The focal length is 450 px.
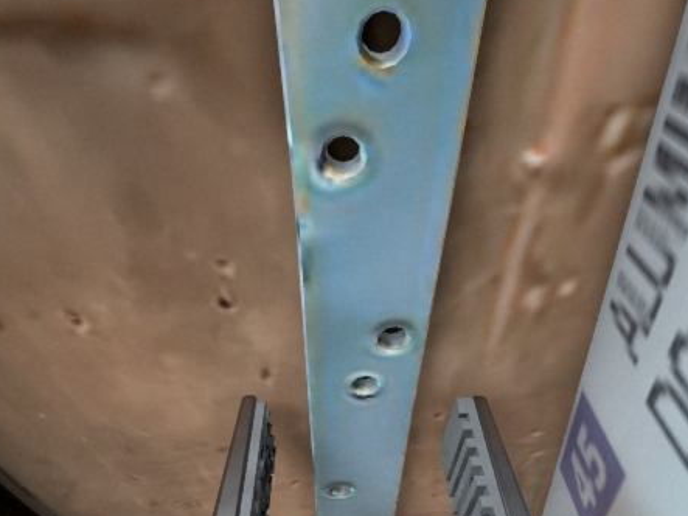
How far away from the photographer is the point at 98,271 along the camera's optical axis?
0.287 feet

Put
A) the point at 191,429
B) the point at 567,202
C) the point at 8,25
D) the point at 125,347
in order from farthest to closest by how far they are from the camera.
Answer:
the point at 191,429 > the point at 125,347 > the point at 567,202 > the point at 8,25

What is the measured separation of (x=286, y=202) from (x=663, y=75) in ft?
0.198

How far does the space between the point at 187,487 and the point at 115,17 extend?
0.454ft

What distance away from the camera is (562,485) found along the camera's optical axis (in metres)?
0.133

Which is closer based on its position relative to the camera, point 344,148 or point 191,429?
point 344,148

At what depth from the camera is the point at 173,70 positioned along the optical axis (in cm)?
6.5

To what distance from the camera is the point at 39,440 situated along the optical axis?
12.6cm

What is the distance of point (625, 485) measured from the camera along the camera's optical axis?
0.310 feet

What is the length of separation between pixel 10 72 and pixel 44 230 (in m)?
0.029

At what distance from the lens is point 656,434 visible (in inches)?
3.17

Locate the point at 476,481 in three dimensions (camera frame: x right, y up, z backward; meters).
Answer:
(0.026, -0.044, -0.090)

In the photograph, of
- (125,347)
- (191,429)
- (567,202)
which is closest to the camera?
(567,202)

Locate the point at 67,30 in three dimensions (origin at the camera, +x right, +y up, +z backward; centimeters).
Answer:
(-3.8, 3.1, -6.1)

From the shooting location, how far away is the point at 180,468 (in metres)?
0.137

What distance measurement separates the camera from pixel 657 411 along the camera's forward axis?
0.079 metres

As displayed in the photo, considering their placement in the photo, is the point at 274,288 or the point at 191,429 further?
the point at 191,429

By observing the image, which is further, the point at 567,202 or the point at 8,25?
the point at 567,202

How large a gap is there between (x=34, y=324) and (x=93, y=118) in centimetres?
5.4

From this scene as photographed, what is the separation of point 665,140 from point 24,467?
0.591 feet

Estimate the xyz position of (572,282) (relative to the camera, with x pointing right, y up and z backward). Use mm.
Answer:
(46, -5, -92)

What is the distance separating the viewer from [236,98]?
6.7 cm

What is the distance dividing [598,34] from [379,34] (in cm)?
3.0
